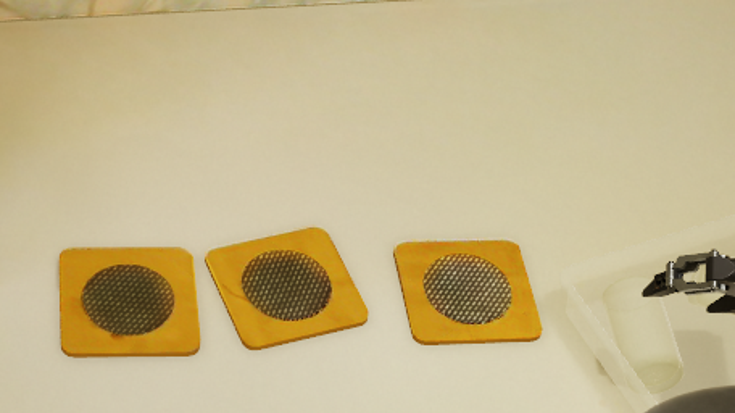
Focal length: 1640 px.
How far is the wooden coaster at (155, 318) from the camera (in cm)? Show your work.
Actual size ≈ 14.8 cm
Edge pixels: (60, 302), (198, 302)
Size in the image = 198 − 60 = 138 px
Distance from the camera = focal length × actual size ÷ size in the image = 1640 × 14.8 ÷ 138 = 175.9 cm
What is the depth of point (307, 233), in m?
1.848
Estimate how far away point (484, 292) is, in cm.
182.4
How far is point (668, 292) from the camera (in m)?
1.650
